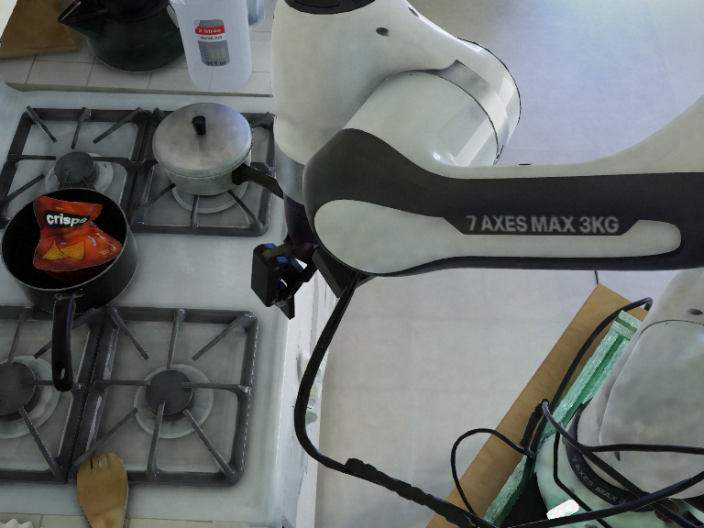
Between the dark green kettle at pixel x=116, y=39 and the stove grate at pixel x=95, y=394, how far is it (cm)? 65.4 cm.
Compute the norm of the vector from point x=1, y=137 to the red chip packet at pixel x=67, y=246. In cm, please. 35.0 cm.
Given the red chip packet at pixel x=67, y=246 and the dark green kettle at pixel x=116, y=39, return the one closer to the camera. The red chip packet.
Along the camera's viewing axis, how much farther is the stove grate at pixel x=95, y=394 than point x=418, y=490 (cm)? 61.2 cm.
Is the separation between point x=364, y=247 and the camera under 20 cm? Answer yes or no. No.
